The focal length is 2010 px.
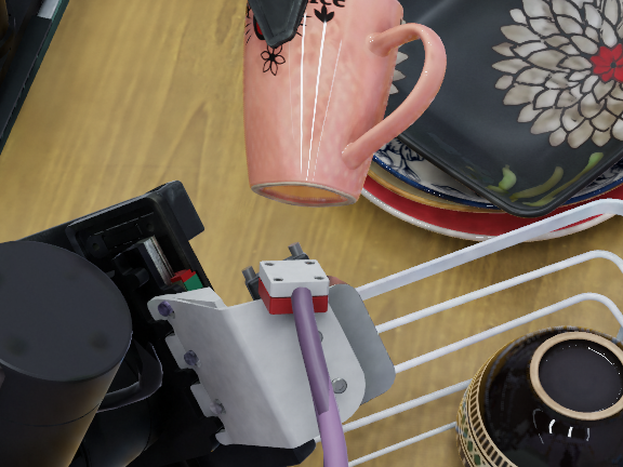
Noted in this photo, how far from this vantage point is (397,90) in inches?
45.66

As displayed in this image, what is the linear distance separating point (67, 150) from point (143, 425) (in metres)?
0.498

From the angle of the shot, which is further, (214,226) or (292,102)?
(214,226)

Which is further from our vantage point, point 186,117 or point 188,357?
point 186,117

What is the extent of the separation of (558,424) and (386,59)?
0.225m

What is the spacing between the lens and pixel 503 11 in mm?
1199

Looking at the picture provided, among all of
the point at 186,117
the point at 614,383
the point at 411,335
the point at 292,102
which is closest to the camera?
the point at 292,102

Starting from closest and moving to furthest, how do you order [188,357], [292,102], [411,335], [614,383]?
[188,357]
[292,102]
[614,383]
[411,335]

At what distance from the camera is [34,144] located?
1197mm

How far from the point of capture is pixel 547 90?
45.85 inches

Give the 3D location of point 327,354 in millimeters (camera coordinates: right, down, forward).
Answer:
(5, 41, 682)

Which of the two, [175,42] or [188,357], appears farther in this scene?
[175,42]

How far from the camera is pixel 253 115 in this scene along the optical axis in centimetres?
86.9

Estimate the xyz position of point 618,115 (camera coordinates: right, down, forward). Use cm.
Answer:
(17.6, -6.8, 114.8)

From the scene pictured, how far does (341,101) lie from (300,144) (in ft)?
0.084

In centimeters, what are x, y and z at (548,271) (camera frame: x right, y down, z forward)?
(12.3, 2.0, 104.1)

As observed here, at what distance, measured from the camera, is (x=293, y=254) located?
0.688m

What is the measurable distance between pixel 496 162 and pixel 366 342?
1.501ft

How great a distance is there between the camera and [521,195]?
110.9cm

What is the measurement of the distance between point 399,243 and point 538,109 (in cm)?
11.1

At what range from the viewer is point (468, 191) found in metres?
1.129

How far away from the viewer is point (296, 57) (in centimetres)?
85.7

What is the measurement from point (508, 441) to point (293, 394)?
339 millimetres
